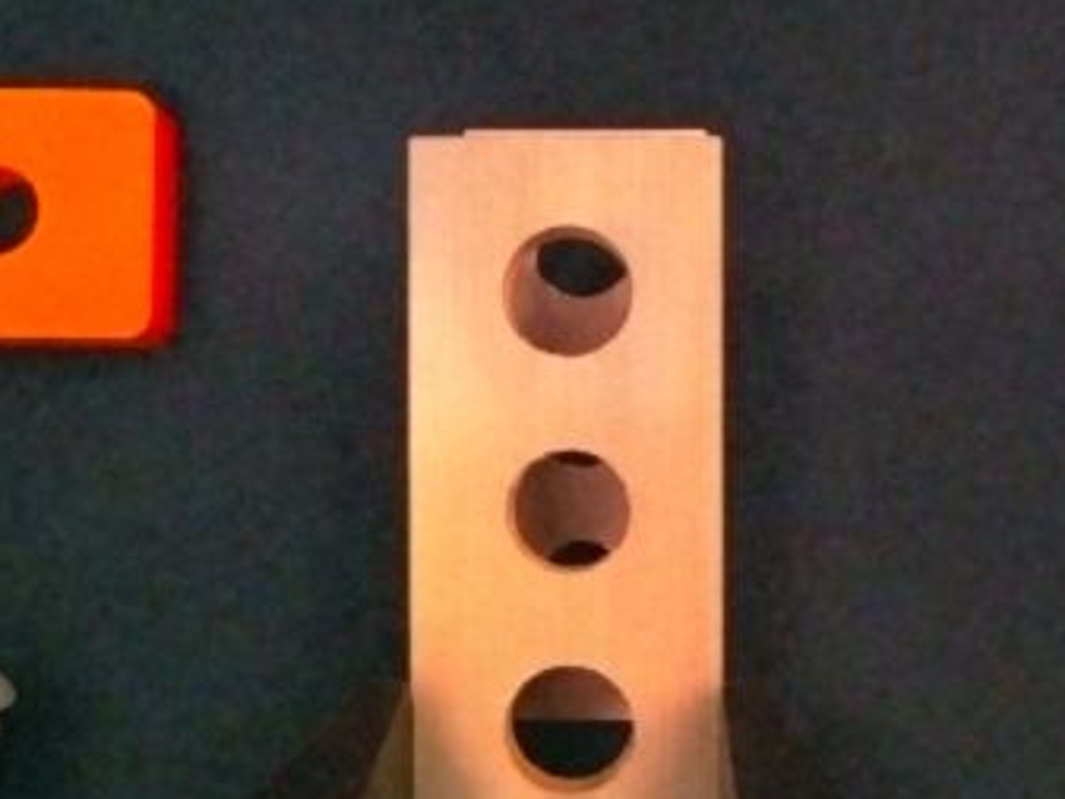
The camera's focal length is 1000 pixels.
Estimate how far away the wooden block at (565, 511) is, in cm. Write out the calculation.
Actual span ~ 2.9 cm
Opposite edges: (410, 511), (723, 511)
Span in pixels = 723 - 410 = 313 px
Distance from the camera = focal length * actual span / span in pixels = 1000 * 2.9 / 313 = 9.3 cm
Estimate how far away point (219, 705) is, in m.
0.121
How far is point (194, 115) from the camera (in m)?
0.126
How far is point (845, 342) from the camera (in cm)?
12.4
